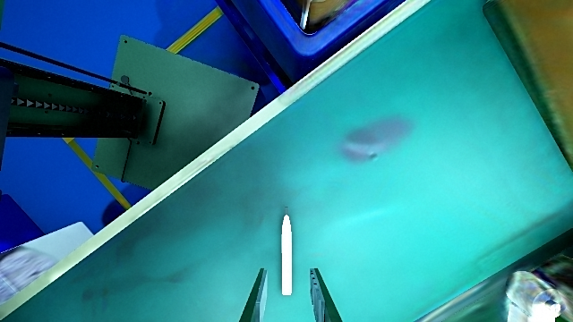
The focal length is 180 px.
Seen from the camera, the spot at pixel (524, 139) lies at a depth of 0.178 meters.
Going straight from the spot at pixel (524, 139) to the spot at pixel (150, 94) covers 0.901 meters.
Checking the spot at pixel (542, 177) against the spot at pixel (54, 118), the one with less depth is the spot at pixel (542, 177).
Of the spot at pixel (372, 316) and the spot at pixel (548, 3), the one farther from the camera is the spot at pixel (372, 316).
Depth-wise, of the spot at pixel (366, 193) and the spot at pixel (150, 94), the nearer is the spot at pixel (366, 193).
